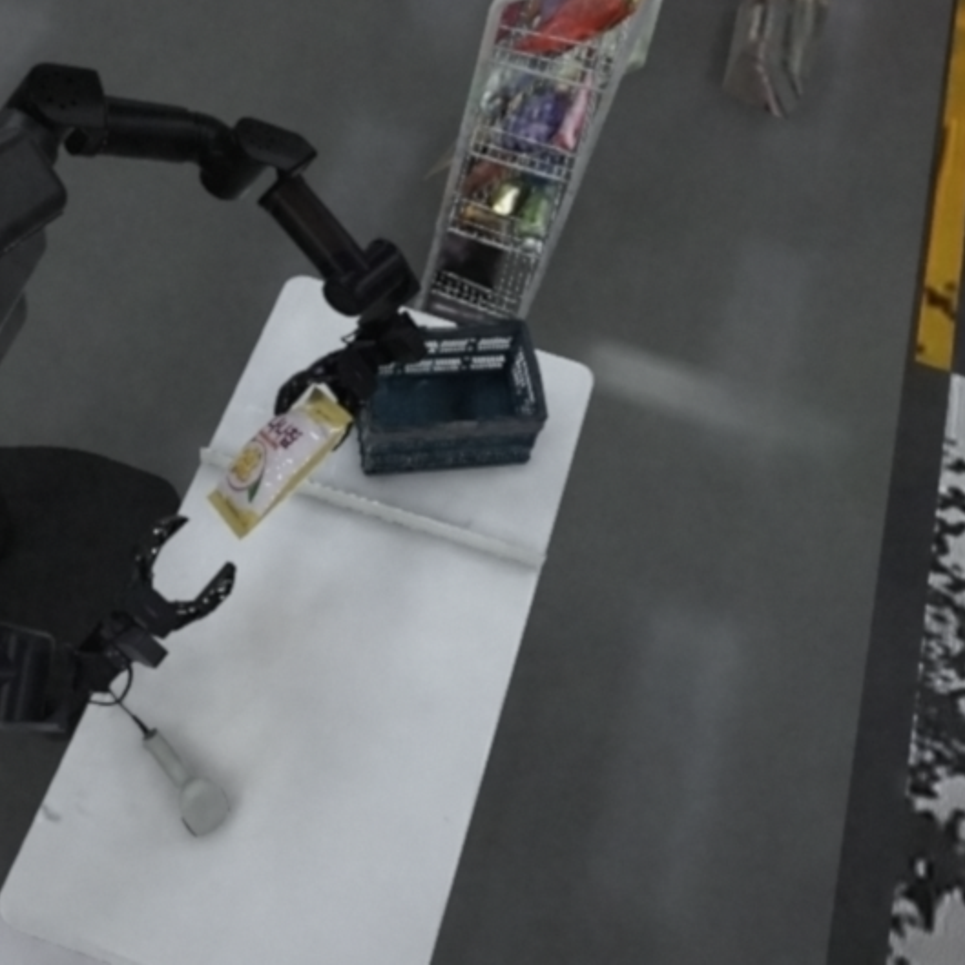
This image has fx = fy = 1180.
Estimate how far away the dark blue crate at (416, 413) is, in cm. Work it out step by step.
Real size ≈ 24.9 cm
Edge pixels: (444, 326), (455, 470)
Apparent size = √((455 - 444)² + (470 - 326)²) = 144 px
Depth = focal length · real size / apparent size = 1180 · 24.9 / 144 = 204.0 cm
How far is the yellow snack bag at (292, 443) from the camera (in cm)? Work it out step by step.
Real size ≈ 22.7 cm
Edge pixels: (221, 515), (334, 403)
Apparent size = √((334 - 221)² + (515 - 403)²) = 159 px
Depth = focal length · real size / apparent size = 1180 · 22.7 / 159 = 168.5 cm
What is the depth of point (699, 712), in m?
2.68
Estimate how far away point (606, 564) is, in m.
2.84
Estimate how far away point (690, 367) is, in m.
3.15
